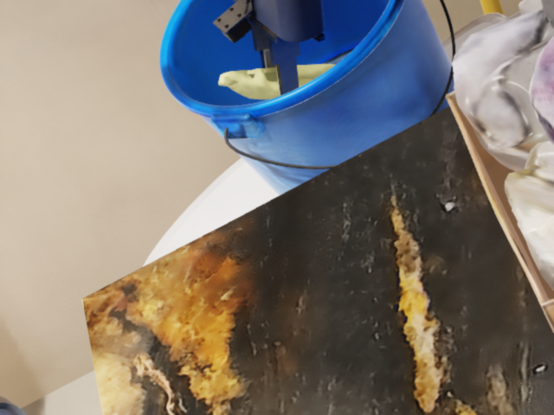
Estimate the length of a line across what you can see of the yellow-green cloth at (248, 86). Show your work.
Real span ≈ 2.8 cm
Edges: (247, 70), (249, 98)
Span in the image = √((249 - 247)² + (98 - 70)²) = 28 px
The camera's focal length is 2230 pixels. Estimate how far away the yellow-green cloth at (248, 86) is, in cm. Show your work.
Depth = focal length · real span / span in the image = 2230 · 2.8 / 28 = 223.0 cm
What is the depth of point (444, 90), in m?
2.17
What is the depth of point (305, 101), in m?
2.06
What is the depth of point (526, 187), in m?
1.55
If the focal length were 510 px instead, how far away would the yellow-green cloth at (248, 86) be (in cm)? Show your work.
Depth = focal length · real span / span in the image = 510 · 2.8 / 28 = 51.0 cm
